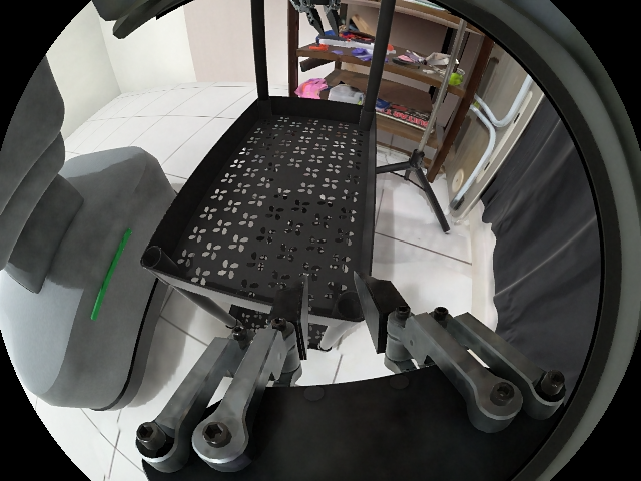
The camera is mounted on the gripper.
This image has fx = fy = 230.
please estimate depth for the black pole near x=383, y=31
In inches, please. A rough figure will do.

Maybe 8 inches.

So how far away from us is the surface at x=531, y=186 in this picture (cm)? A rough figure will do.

About 31 centimeters.

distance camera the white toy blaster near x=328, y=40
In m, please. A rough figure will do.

That's 0.38 meters.

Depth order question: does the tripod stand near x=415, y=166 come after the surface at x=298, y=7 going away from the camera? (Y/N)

Y

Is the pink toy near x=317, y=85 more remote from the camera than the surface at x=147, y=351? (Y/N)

Y

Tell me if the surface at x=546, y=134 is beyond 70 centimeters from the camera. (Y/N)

N

